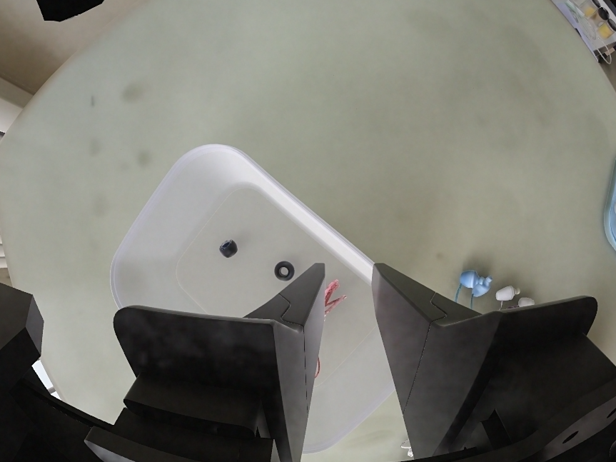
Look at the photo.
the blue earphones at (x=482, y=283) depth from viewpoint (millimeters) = 179
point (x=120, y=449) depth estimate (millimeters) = 25
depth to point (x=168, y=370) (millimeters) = 42
